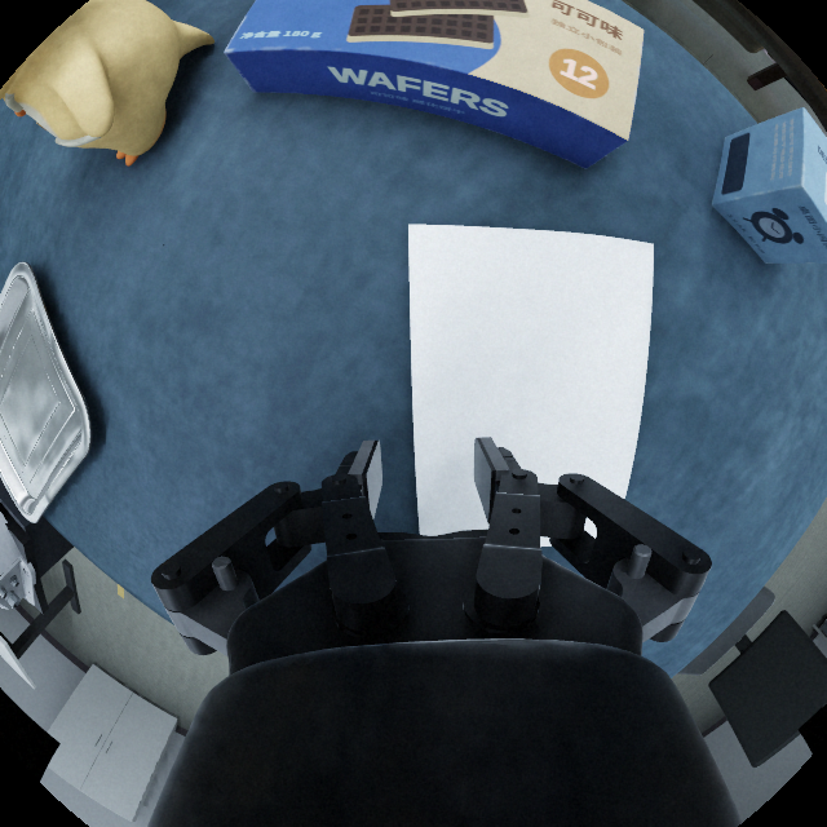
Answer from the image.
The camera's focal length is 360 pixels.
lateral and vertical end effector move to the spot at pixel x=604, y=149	9.0 cm right, then 15.6 cm up
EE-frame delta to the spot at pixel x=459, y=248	1.7 cm right, then 9.8 cm up, then 5.1 cm forward
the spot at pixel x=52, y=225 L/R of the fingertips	Left
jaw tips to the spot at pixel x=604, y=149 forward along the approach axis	2.2 cm
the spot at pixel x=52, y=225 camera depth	16.3 cm
